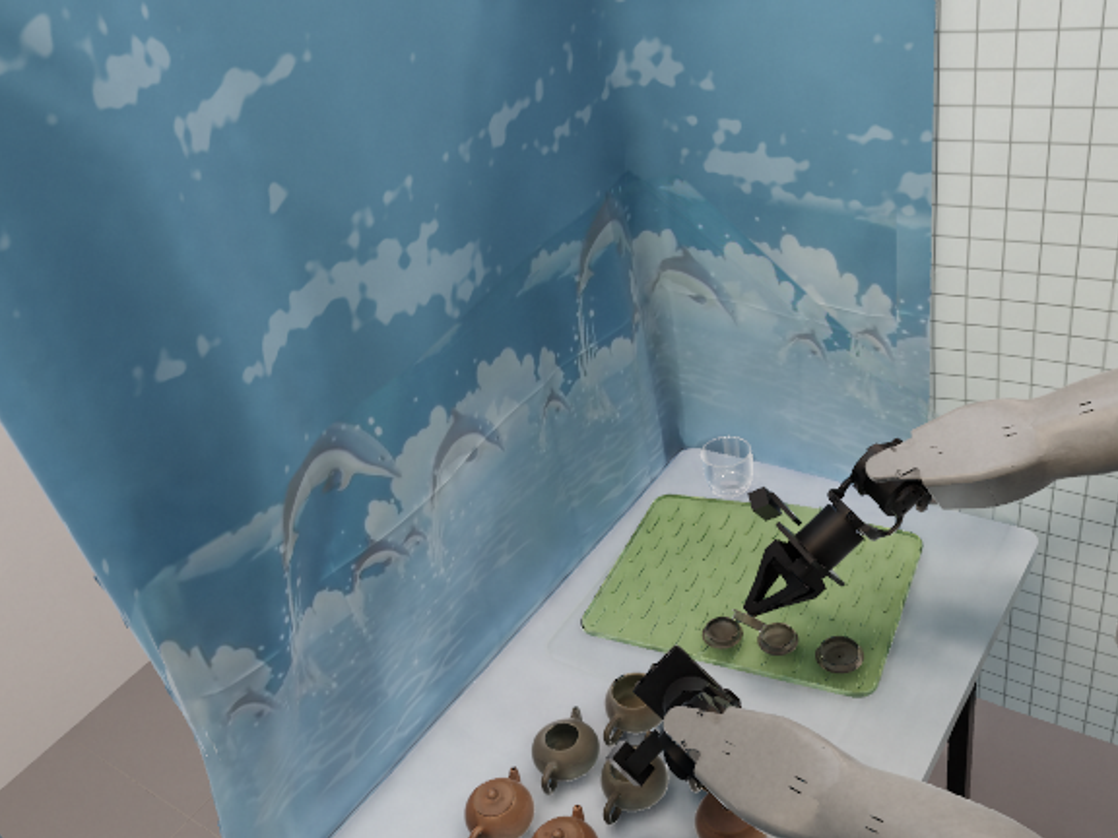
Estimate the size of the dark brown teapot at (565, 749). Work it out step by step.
Physical span: about 8.1 cm
Edge pixels: (536, 767), (595, 731)
Apparent span = sqrt((595 - 536)^2 + (767 - 731)^2) = 69 px
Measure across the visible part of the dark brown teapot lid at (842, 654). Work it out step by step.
Physical span: about 5.7 cm
Edge pixels: (815, 654), (863, 654)
Apparent span = 863 - 815 = 48 px
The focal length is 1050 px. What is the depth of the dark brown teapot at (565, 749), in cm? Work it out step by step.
Depth = focal length * physical span / apparent span = 1050 * 8.1 / 69 = 123.3 cm
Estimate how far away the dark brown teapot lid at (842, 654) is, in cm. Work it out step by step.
Depth = focal length * physical span / apparent span = 1050 * 5.7 / 48 = 124.7 cm
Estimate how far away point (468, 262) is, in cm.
123.2
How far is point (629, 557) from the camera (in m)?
1.53
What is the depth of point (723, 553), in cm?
149.7
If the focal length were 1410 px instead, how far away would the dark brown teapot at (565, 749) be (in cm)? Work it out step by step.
Depth = focal length * physical span / apparent span = 1410 * 8.1 / 69 = 165.5 cm
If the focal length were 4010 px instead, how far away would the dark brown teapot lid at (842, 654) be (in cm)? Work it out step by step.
Depth = focal length * physical span / apparent span = 4010 * 5.7 / 48 = 476.2 cm
